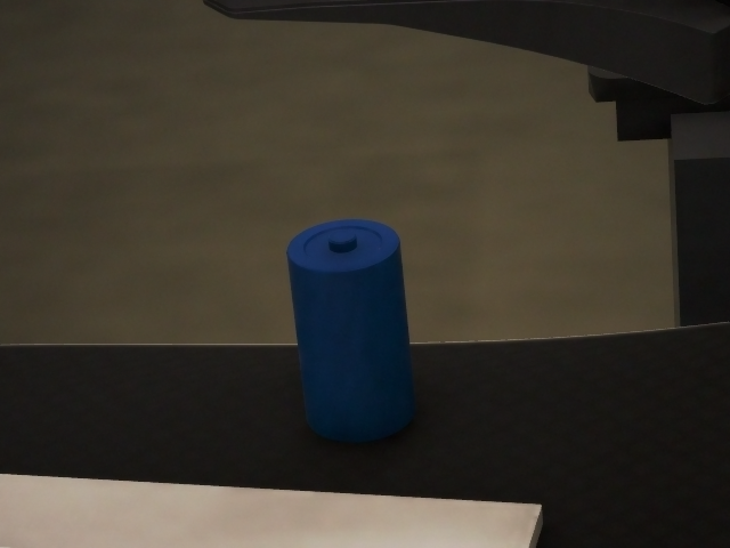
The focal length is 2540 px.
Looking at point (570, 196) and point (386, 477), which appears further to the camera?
point (570, 196)

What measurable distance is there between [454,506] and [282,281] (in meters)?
1.726

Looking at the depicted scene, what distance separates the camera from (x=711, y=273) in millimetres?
928

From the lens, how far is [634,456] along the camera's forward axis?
2.413ft

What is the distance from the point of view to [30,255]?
8.293 feet

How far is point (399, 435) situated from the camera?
0.757 m

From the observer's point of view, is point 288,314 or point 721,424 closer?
point 721,424

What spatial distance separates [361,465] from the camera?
74.5cm

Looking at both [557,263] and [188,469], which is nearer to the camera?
[188,469]

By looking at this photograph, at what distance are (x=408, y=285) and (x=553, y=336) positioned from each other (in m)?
0.174

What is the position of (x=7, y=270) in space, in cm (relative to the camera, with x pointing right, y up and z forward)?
(-35.2, 0.4, 250.4)

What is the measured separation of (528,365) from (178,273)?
1689mm

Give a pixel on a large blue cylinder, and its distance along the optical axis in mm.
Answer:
(376,396), 748 mm

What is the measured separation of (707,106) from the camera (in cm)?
93.8

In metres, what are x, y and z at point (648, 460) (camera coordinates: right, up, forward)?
(0.082, -0.054, 0.733)

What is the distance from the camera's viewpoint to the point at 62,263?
8.223ft

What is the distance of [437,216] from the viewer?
99.27 inches

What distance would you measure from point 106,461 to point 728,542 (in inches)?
7.44
